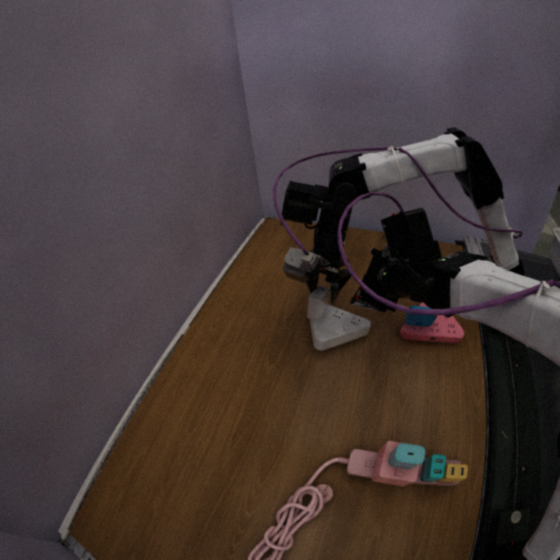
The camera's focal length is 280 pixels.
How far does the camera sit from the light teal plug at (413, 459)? 286 mm
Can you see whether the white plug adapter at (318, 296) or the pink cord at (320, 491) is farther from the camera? the white plug adapter
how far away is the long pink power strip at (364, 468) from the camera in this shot 366 mm
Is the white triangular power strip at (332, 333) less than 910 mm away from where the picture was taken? yes
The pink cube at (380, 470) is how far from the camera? 315 mm
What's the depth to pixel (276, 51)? 620 mm
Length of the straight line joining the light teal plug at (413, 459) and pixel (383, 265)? 311 mm
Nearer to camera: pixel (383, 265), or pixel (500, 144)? pixel (383, 265)
